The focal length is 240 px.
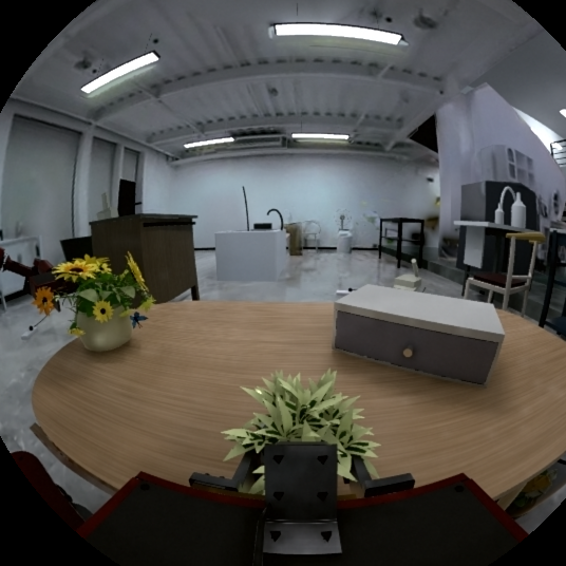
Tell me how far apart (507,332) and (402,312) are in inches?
12.32

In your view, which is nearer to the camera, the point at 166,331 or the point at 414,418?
the point at 414,418

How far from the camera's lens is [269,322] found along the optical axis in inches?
18.79

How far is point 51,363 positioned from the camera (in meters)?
0.254

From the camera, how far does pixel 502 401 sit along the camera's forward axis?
174mm

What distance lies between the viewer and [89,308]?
30.5 cm

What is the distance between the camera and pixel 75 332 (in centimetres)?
25.5

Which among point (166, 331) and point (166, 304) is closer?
point (166, 331)

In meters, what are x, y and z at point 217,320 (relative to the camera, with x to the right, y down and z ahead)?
(-0.140, 0.079, 0.487)

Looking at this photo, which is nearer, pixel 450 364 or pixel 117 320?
pixel 450 364

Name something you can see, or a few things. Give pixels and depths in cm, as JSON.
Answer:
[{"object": "potted sunflower plant", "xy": [109, 308], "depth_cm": 29.3}, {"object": "desktop storage box", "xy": [384, 331], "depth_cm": 29.9}, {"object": "small green plant", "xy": [290, 411], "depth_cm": 14.6}]

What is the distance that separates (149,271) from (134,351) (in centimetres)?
111.4

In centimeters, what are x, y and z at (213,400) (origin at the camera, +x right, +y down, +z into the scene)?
(-8.3, 13.8, 24.9)

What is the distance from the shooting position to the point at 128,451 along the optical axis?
15.5 centimetres

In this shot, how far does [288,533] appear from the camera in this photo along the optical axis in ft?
0.167

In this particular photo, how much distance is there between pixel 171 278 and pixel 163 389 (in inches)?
57.59

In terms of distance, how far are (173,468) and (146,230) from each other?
54.50 inches

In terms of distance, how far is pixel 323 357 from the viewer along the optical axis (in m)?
0.342
